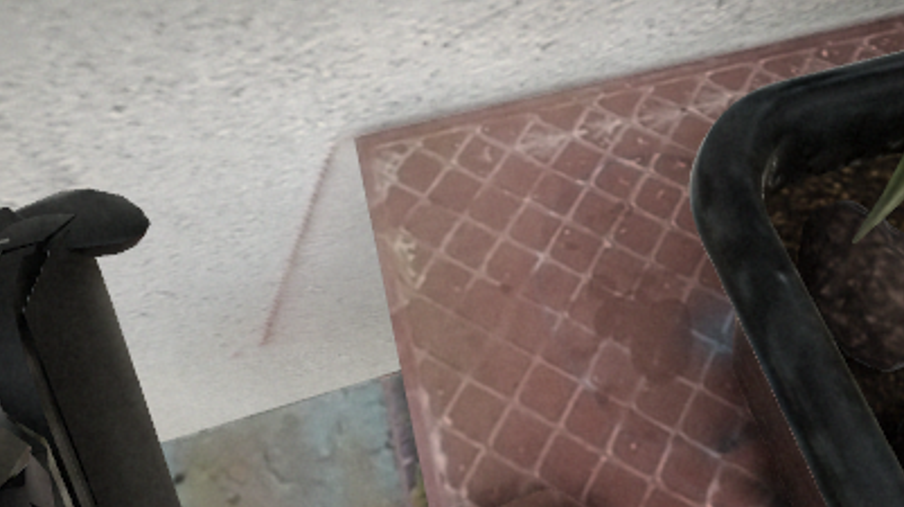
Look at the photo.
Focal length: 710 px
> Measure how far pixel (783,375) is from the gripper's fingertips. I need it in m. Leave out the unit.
0.088
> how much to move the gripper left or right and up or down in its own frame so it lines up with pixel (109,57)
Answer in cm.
left 20.8 / down 1.2
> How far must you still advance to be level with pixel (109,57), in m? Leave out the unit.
0.225
